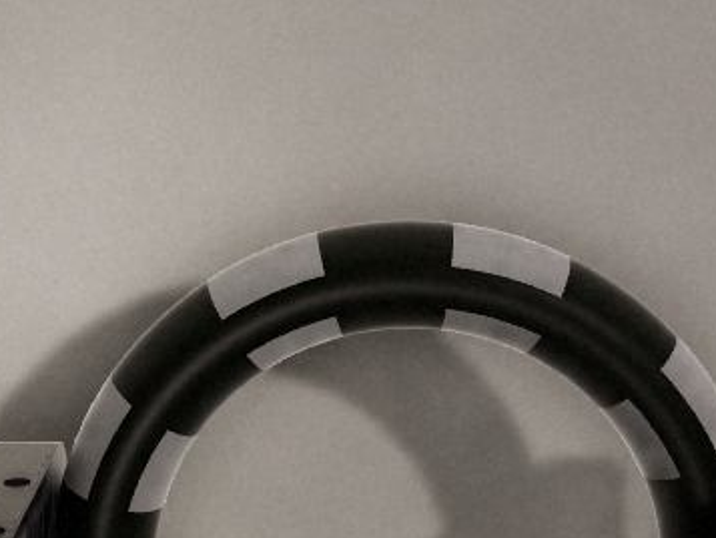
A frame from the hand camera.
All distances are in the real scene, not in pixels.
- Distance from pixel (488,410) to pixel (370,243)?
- About 0.041 meters.
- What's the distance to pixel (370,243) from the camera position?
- About 0.139 meters.
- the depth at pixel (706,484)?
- About 0.141 meters.
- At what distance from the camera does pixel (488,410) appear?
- About 0.174 meters.
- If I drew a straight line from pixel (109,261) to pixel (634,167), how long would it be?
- About 0.052 meters.
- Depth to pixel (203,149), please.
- About 0.167 meters.
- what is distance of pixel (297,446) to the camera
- About 0.175 meters.
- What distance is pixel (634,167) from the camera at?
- About 0.169 meters.
